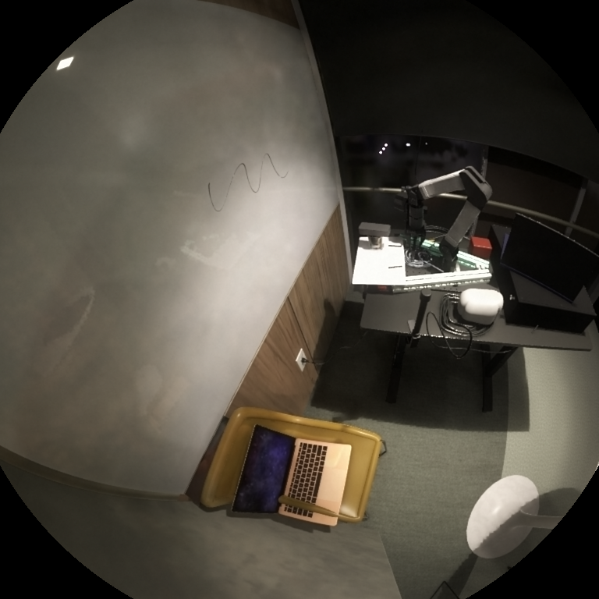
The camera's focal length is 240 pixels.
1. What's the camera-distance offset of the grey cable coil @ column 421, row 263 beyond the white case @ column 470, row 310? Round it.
24 centimetres
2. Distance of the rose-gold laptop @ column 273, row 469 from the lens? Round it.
64 centimetres
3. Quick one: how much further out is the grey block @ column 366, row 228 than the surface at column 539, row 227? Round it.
46 centimetres
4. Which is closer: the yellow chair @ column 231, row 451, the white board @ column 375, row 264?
the yellow chair
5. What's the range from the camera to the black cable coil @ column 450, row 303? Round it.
73 centimetres
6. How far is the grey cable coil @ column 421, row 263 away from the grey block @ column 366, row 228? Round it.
27 centimetres
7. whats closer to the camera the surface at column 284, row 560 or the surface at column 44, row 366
the surface at column 44, row 366
